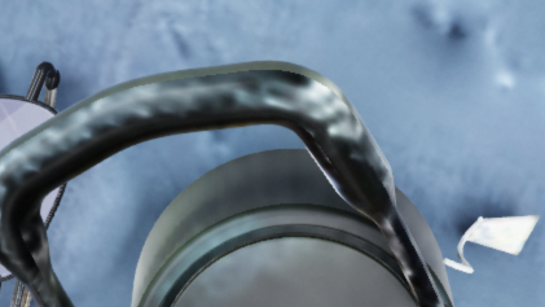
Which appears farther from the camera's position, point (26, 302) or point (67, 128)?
point (26, 302)

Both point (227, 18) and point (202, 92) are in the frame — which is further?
point (227, 18)

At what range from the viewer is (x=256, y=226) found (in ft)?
0.544

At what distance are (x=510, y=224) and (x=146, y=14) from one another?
4.74 inches

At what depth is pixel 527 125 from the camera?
22.0cm

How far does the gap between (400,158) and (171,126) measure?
3.91 inches

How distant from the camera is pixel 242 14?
0.713ft

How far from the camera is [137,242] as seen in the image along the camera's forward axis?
0.734 ft

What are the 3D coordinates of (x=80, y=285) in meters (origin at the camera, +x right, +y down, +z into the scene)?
(-0.058, 0.040, 0.225)

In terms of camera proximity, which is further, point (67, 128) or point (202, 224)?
point (202, 224)

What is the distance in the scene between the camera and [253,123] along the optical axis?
140mm

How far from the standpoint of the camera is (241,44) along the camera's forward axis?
21.8 centimetres

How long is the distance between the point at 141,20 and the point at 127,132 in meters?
0.085

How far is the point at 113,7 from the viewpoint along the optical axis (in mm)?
218

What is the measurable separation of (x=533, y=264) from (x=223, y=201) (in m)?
0.104

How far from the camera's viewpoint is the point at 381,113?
8.65 inches

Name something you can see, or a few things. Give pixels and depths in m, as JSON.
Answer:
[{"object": "dark teapot", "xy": [332, 198], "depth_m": 0.173}]

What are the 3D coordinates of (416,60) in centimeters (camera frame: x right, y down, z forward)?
(4.2, -2.7, 21.8)
